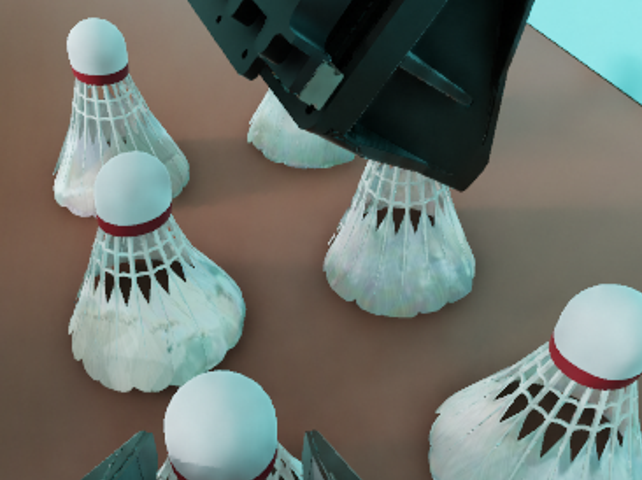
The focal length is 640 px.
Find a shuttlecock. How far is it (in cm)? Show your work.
Location: (174, 326)
Opposite edges: (70, 319), (191, 245)
Apparent span = sqrt((191 - 70)^2 + (319 - 245)^2) = 142 px
Actual span: about 5.0 cm
Depth = focal length * actual span / apparent span = 640 * 5.0 / 142 = 22.5 cm
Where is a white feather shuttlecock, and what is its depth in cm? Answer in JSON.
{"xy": [214, 428], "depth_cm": 12.3}
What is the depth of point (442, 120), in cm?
18.4
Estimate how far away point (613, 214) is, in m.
0.274
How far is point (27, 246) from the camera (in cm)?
26.7
